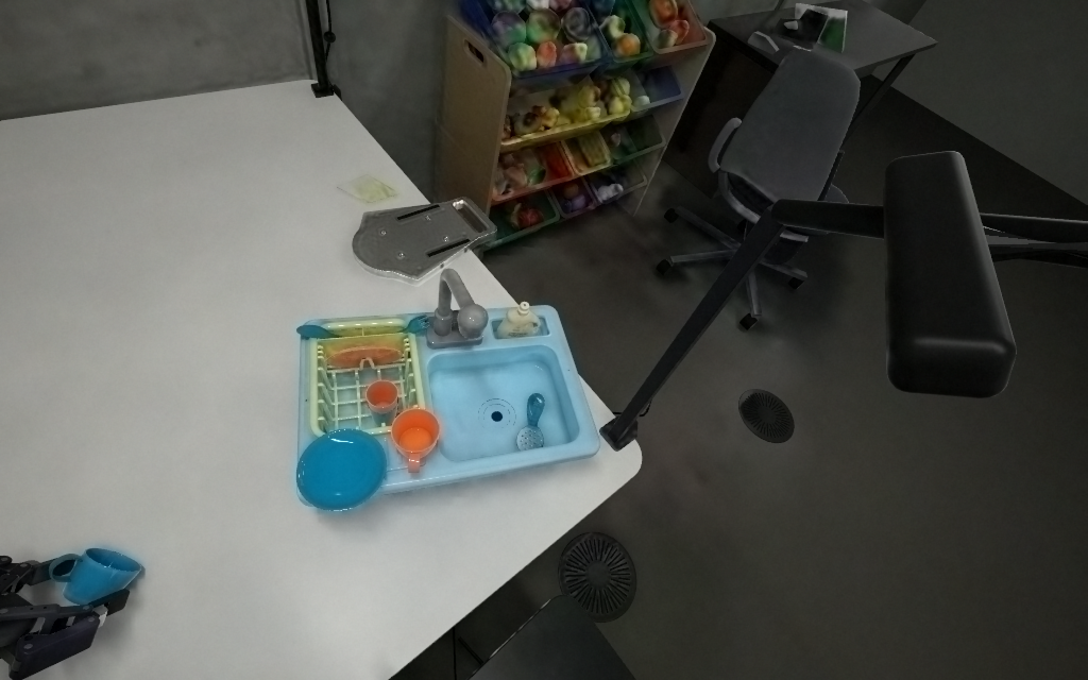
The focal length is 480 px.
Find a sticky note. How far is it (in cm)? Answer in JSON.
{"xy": [370, 188], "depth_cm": 101.0}
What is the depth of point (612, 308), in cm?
186.4
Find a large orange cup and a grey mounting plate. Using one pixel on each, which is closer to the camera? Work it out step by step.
Large orange cup: pixel (421, 429), depth ≈ 62.4 cm
Grey mounting plate: pixel (410, 243), depth ≈ 92.0 cm
Comparison: 62.4 < 92.0
Answer: large orange cup
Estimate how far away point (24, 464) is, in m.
0.60
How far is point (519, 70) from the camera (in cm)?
124.0
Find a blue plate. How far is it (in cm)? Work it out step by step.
Location: (322, 475)
Edge pixels: (313, 442), (369, 498)
Apparent size = √((369 - 313)² + (498 - 442)²) = 79 px
Physical size ≈ 9.9 cm
Depth = focal length × physical size / apparent size = 480 × 9.9 / 79 = 60.2 cm
